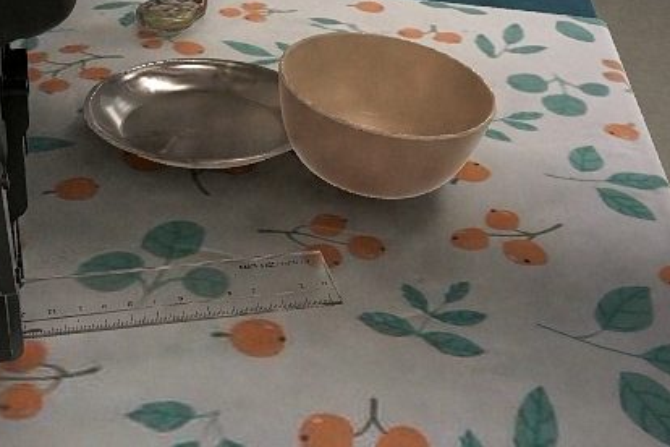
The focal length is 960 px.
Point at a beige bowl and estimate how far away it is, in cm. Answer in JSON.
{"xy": [397, 101], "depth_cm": 57.9}
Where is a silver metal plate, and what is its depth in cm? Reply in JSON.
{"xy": [246, 120], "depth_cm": 60.1}
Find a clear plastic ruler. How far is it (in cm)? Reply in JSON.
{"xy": [96, 290], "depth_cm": 38.4}
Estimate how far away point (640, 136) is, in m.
0.625
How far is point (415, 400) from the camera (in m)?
0.394
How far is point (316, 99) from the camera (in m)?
0.566
